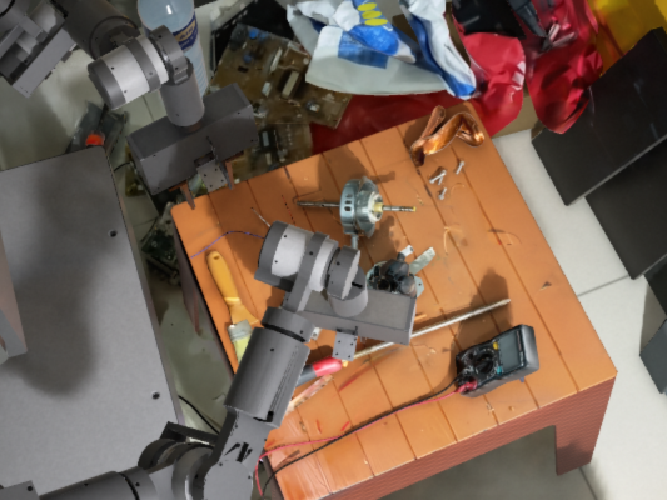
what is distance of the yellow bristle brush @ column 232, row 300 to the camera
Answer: around 1.81 m
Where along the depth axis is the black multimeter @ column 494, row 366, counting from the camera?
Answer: around 1.70 m
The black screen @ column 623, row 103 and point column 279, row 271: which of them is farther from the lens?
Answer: the black screen @ column 623, row 103
